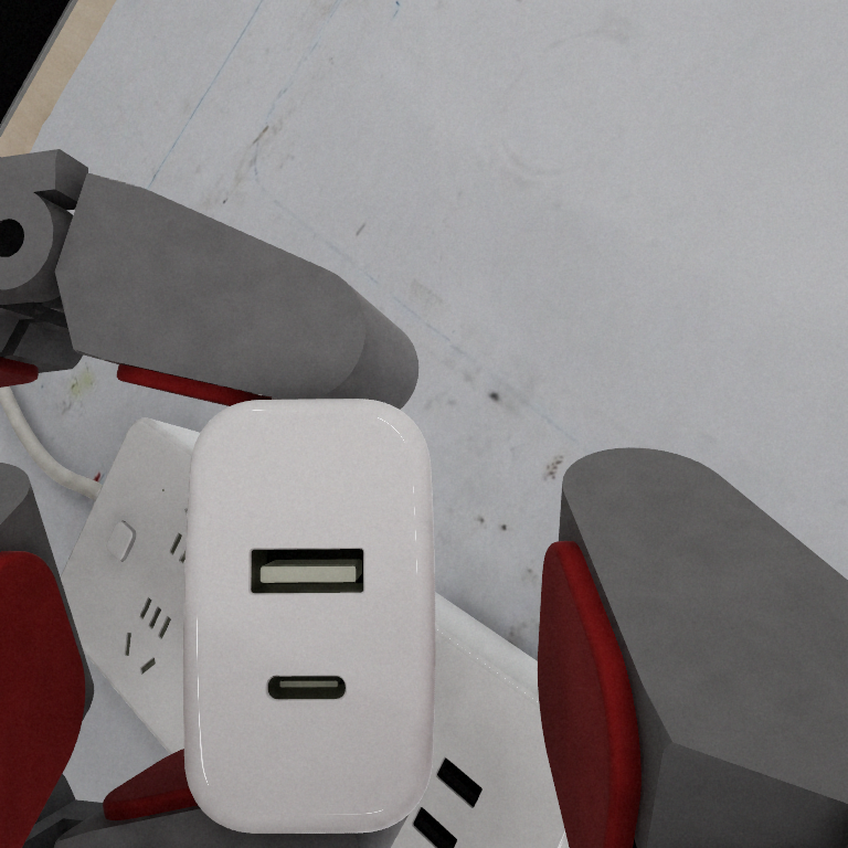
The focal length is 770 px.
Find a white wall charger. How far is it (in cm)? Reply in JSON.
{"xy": [279, 486], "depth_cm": 8.7}
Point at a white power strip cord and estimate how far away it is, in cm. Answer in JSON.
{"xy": [50, 462], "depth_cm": 35.7}
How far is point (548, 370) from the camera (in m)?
0.236
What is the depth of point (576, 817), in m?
0.079
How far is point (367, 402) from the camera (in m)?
0.088
